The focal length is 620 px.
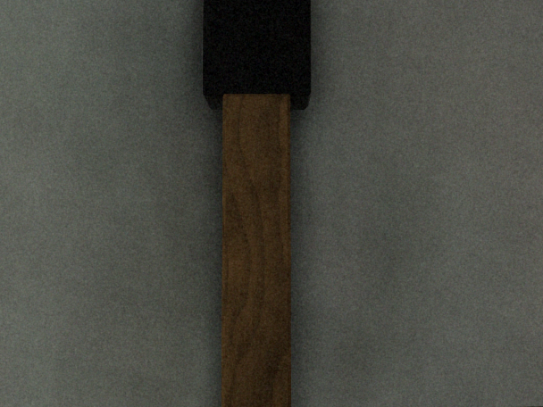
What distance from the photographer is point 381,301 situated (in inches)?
6.62

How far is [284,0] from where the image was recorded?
148 mm

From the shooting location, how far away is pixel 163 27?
0.173 metres

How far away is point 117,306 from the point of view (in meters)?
0.168

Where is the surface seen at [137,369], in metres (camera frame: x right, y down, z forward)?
(-0.036, 0.044, 0.167)

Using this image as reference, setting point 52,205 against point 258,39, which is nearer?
point 258,39

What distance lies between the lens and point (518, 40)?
0.567 ft

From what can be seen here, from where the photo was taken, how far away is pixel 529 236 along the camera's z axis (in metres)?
0.169

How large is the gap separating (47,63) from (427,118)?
0.106 meters

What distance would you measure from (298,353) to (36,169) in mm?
87

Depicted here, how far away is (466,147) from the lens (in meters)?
0.171

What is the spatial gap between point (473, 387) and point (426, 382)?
13 mm

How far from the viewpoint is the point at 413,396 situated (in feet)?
0.547

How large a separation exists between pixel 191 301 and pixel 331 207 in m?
0.046

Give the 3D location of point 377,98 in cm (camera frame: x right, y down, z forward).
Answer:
(2.9, -2.9, 17.2)

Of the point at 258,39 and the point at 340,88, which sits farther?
the point at 340,88
